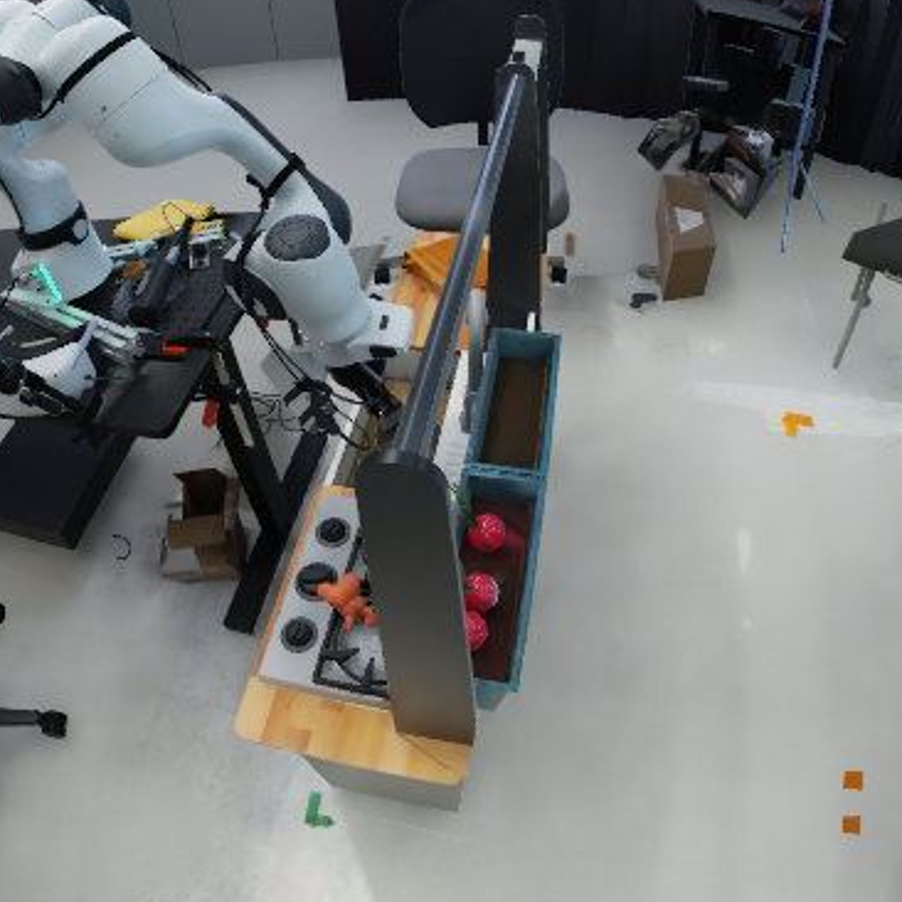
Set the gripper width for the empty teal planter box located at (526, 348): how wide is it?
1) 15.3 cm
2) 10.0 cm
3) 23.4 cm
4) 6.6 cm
2
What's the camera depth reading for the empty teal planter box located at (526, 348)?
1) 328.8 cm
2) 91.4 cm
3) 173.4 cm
2
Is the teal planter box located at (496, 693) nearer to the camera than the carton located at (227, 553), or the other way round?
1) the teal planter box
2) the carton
1
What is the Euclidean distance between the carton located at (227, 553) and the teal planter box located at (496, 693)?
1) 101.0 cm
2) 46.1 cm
1
